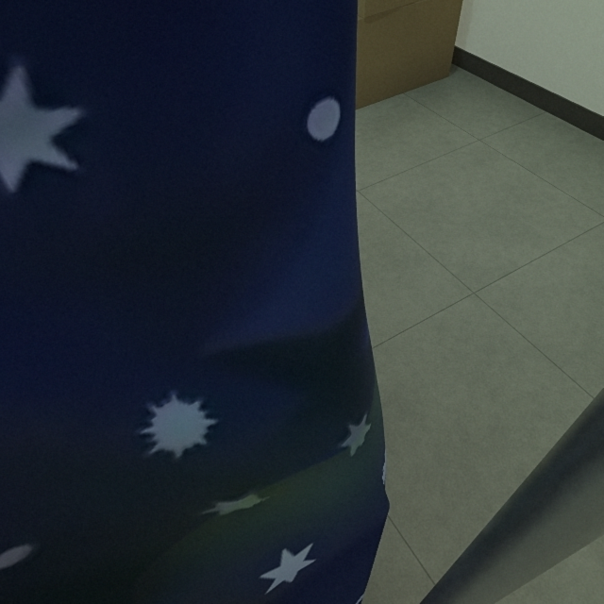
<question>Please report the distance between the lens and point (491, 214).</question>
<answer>164.2 cm</answer>
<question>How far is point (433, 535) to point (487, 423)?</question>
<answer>30.3 cm</answer>
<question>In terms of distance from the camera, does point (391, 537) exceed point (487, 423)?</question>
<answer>no</answer>
